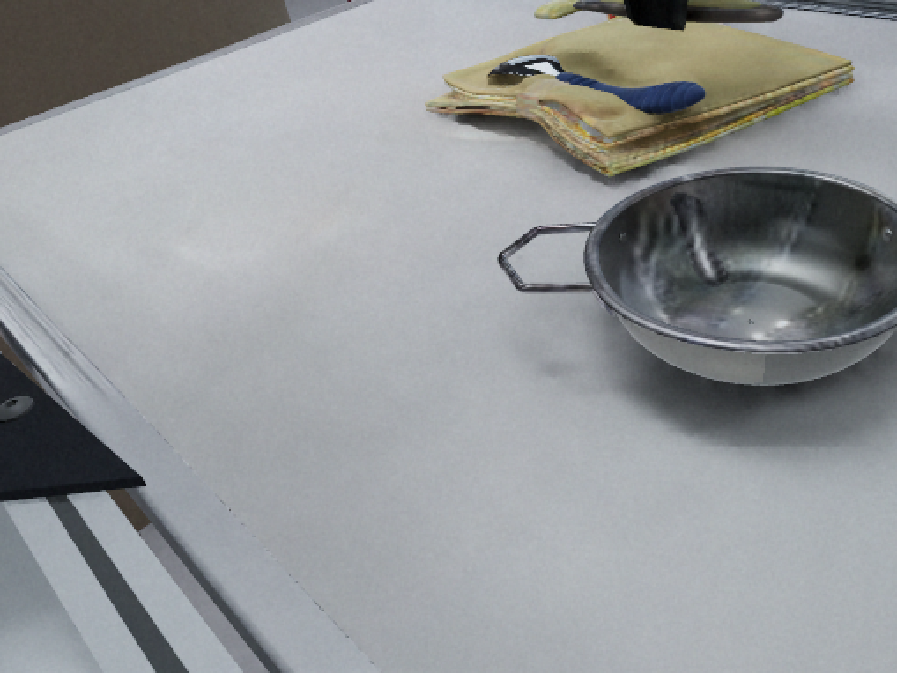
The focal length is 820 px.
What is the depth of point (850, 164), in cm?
32.8
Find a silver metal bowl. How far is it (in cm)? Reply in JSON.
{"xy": [753, 288], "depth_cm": 26.7}
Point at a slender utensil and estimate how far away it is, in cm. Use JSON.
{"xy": [714, 11], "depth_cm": 35.4}
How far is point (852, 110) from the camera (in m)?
0.37
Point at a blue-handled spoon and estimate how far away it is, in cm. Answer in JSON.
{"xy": [672, 96], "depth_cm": 34.2}
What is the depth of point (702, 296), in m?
0.27
